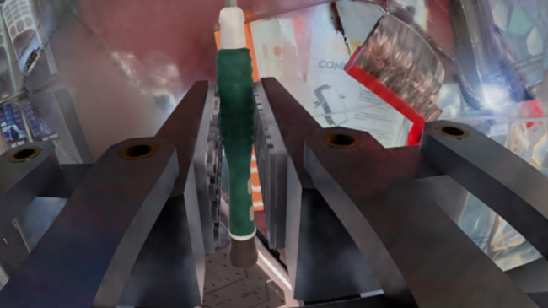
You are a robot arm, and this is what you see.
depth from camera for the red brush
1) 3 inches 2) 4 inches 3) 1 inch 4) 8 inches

2

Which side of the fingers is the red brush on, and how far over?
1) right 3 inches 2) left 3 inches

1

